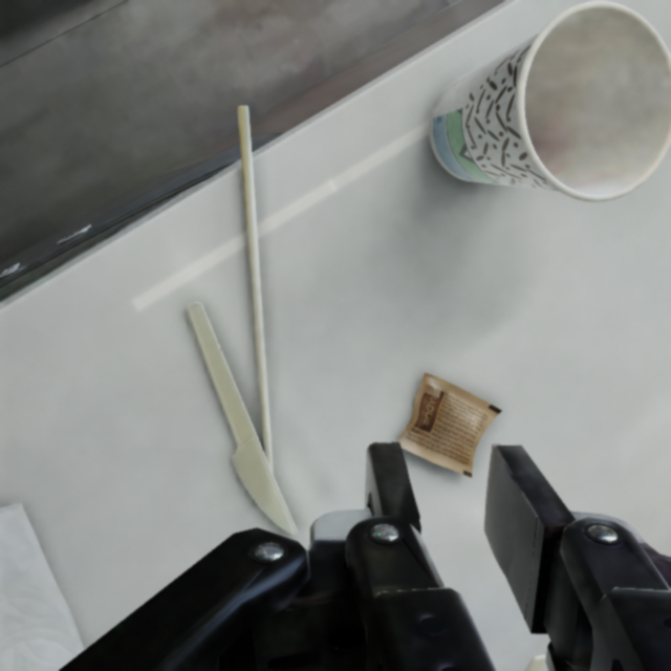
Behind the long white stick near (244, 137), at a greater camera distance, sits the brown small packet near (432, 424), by 6.6 centimeters.
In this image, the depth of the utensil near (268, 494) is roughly 44.2 centimeters.
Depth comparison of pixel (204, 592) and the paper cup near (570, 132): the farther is the paper cup near (570, 132).
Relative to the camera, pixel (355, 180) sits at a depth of 44.0 centimeters.
